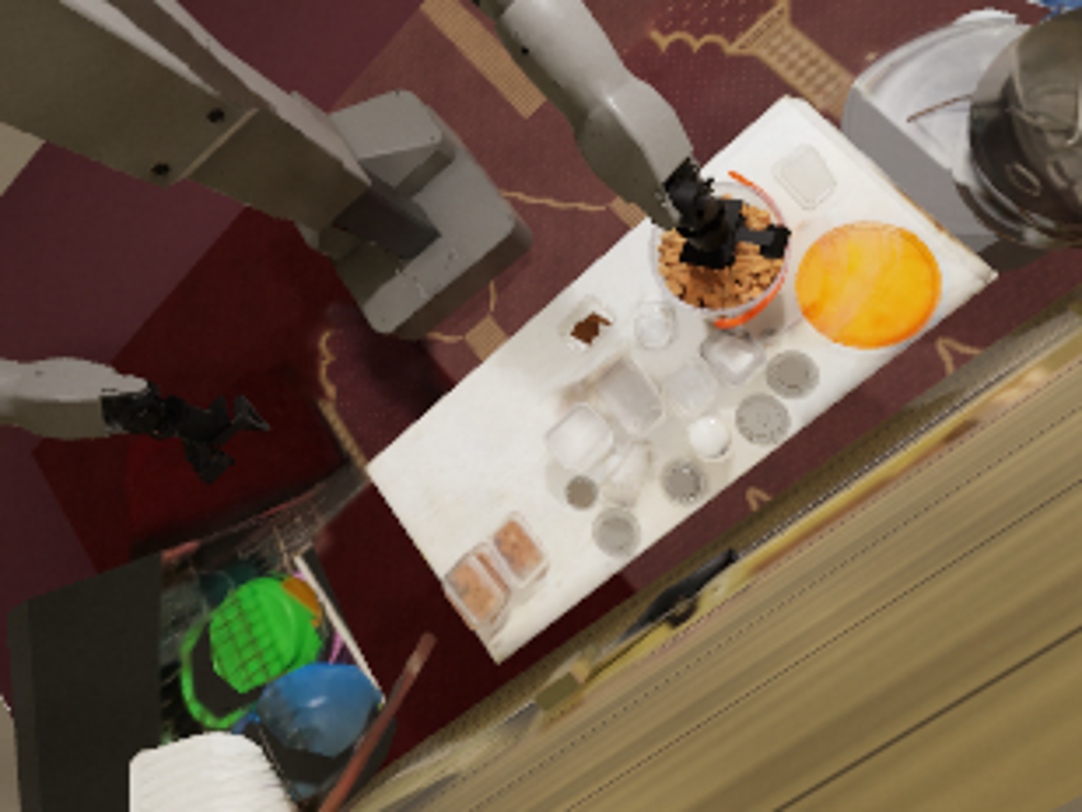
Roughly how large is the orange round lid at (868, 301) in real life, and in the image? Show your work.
True size ≈ 20.8 cm
Endpoints: (868, 221), (868, 349)
Size in pixels = 349 - 221 = 128 px
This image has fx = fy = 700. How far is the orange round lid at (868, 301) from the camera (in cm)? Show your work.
Depth = focal length × true size / size in pixels = 700 × 20.8 / 128 = 113.8 cm
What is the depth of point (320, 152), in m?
1.327
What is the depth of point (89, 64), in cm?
85.7
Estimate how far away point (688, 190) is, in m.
0.862
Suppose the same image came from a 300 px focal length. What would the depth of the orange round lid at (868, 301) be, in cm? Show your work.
Depth = focal length × true size / size in pixels = 300 × 20.8 / 128 = 48.8 cm
